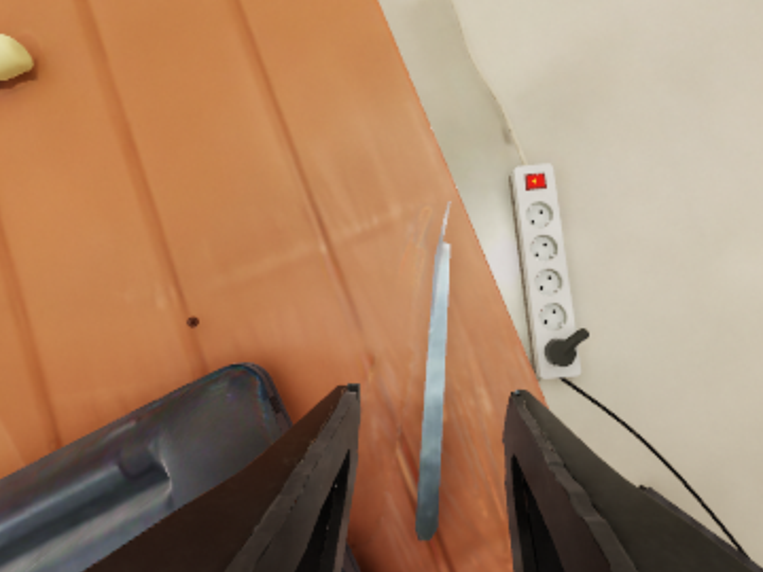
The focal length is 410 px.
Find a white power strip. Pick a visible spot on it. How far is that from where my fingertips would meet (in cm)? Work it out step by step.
Where the fingertips would meet: pixel (431, 411), depth ≈ 9.6 cm
White power strip: pixel (562, 342), depth ≈ 53.6 cm
Forward = object depth - fingertip depth = 53.6 - 9.6 = 44.0 cm
Right of the fingertips ≈ 19.0 cm
Down from the fingertips ≈ 5.6 cm
Straight-line distance = √(forward² + right² + down²) = √(44.0² + 19.0² + 5.6²) = 48.3 cm
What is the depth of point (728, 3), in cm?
64.2
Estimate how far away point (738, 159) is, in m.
0.61
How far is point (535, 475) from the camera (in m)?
0.07
